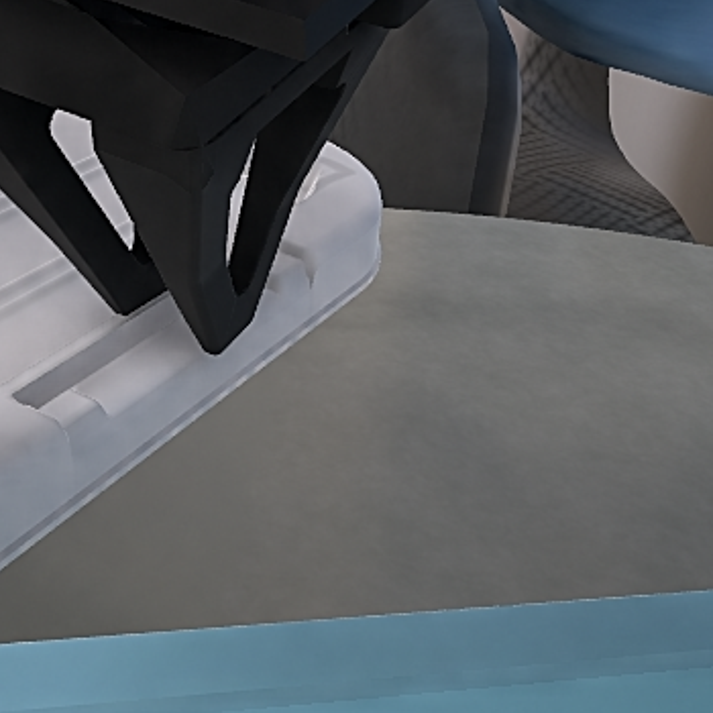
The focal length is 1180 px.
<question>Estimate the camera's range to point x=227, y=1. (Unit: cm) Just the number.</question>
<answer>15.3</answer>
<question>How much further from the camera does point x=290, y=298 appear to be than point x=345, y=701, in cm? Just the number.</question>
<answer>15.7</answer>
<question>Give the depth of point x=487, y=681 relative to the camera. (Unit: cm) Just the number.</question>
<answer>12.8</answer>
